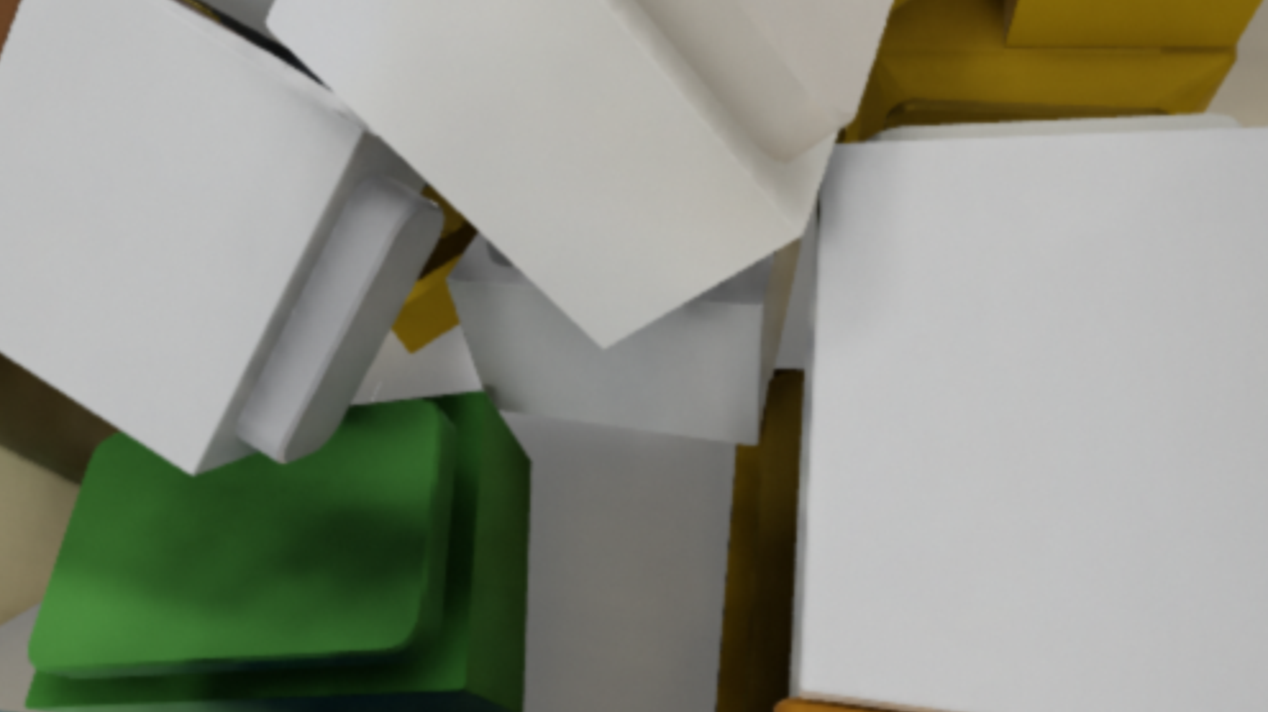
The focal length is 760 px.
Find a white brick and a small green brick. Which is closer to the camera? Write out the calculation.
White brick: at (1200, 408), depth ~ 4.1 cm
Small green brick: at (398, 618), depth ~ 6.9 cm
Compare the depths: 4.1 < 6.9
Closer: white brick
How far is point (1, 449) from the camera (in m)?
0.085
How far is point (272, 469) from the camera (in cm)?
8.0
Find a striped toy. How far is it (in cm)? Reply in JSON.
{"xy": [47, 108], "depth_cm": 6.0}
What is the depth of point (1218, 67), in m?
0.070
